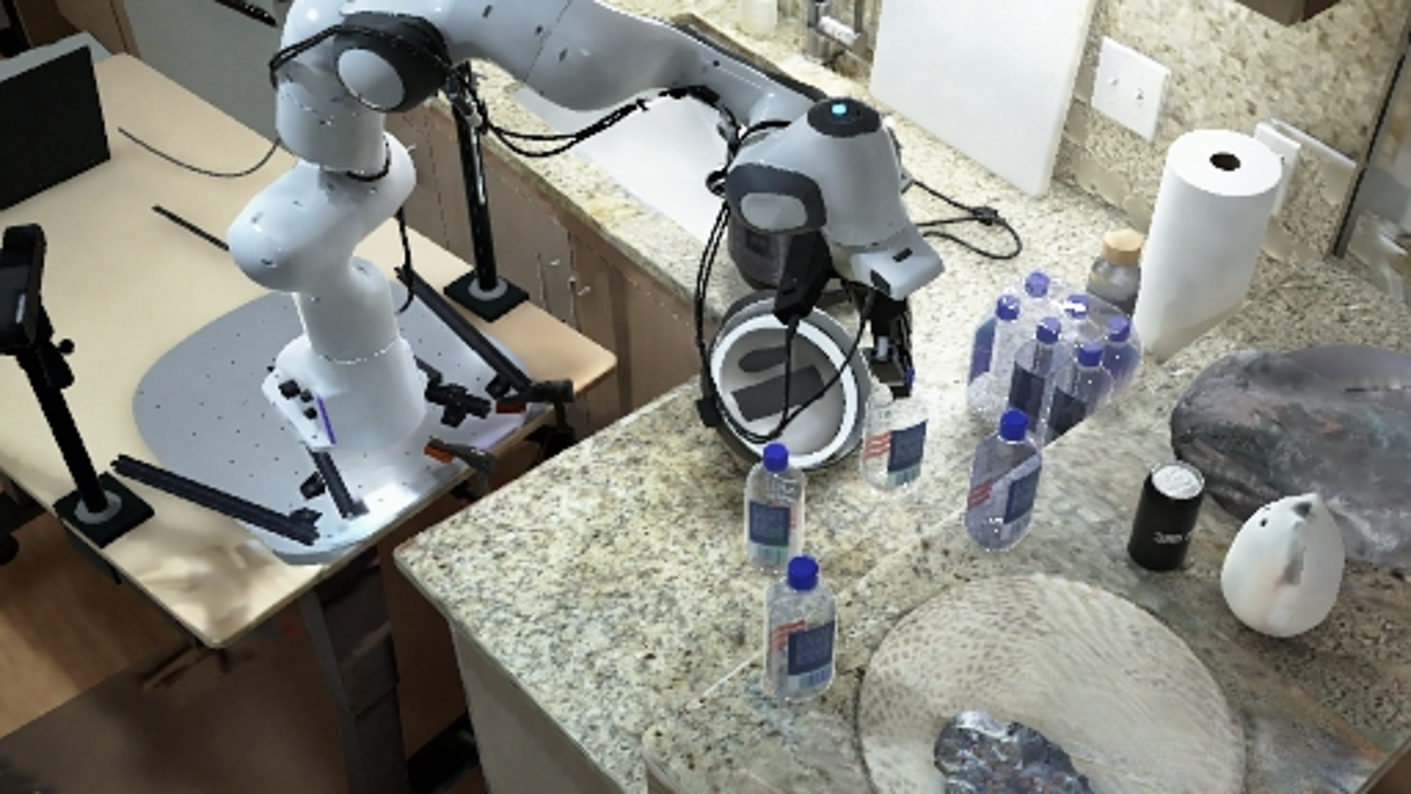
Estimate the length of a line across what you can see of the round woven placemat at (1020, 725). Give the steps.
True size ≈ 38.7 cm
Edges: (865, 677), (1239, 793)
Size in the image = √((1239 − 865)² + (793 − 677)²) = 392 px
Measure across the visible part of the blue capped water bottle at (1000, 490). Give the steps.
True size ≈ 7.4 cm
Edges: (967, 485), (1036, 496)
Size in the image = √((1036 − 967)² + (496 − 485)²) = 70 px
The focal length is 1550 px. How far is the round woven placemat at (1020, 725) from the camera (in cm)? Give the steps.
Depth = focal length × true size ÷ size in the image = 1550 × 38.7 ÷ 392 = 153.0 cm
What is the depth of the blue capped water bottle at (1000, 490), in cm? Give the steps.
Depth = focal length × true size ÷ size in the image = 1550 × 7.4 ÷ 70 = 163.9 cm
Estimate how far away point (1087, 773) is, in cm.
151.9
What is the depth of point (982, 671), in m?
1.597
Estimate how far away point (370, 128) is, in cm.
166.0
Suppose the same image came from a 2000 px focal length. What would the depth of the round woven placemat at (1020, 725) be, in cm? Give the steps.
Depth = focal length × true size ÷ size in the image = 2000 × 38.7 ÷ 392 = 197.4 cm
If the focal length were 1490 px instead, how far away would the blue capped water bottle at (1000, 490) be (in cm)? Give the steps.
Depth = focal length × true size ÷ size in the image = 1490 × 7.4 ÷ 70 = 157.5 cm
